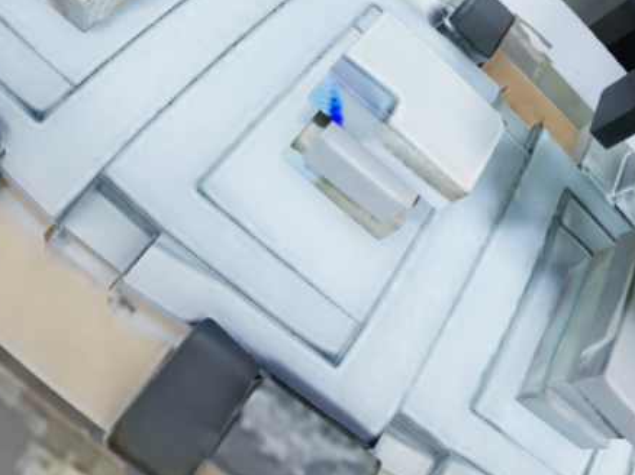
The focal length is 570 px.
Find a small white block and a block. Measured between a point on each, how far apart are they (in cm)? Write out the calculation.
Small white block: pixel (416, 138), depth ≈ 17.9 cm
Block: pixel (534, 387), depth ≈ 23.3 cm
Gap in the image plane ≈ 11.0 cm
Depth gap = 23.3 - 17.9 = 5.4 cm
Straight-line distance = √(gap in the image plane² + depth gap²) = √(11.0² + 5.4²) = 12.3 cm
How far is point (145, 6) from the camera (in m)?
0.21
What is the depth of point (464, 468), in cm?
21.9
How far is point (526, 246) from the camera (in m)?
0.27
